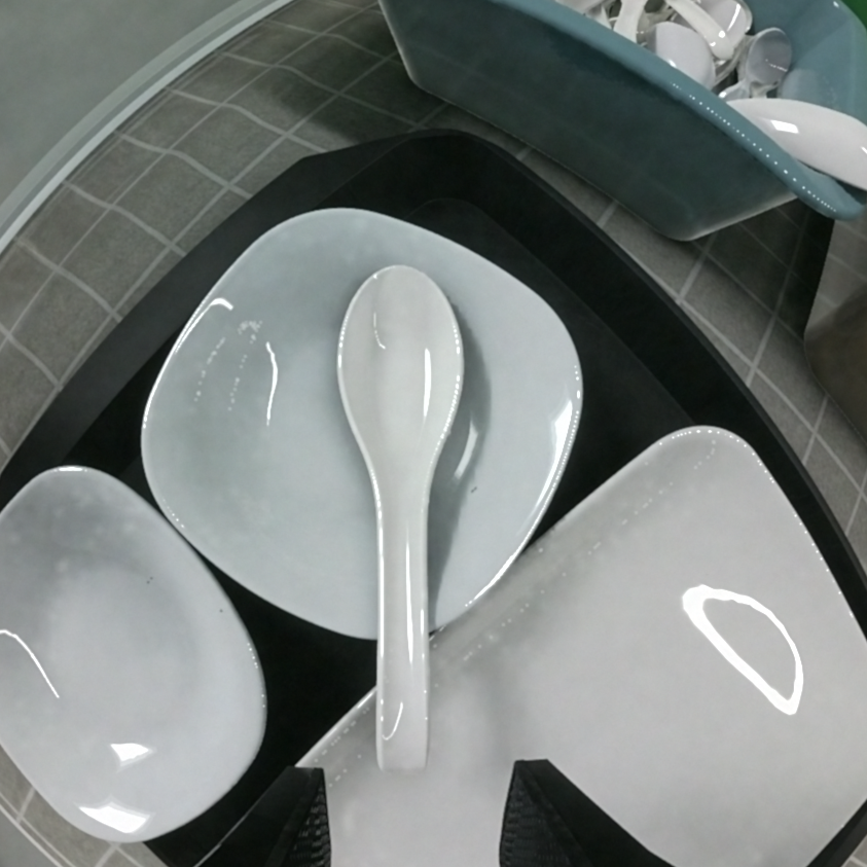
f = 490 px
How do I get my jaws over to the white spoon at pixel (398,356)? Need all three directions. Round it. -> 0 cm left, 9 cm up, 11 cm forward
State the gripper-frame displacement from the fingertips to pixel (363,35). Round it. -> 2 cm left, 28 cm up, 16 cm forward
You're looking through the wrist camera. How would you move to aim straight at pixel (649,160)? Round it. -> 9 cm right, 16 cm up
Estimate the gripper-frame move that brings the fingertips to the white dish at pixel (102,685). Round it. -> 12 cm left, 4 cm down, 9 cm forward
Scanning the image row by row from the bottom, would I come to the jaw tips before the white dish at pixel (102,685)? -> yes
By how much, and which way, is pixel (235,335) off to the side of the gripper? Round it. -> 6 cm left
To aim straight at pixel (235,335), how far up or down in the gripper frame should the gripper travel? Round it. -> 9 cm up
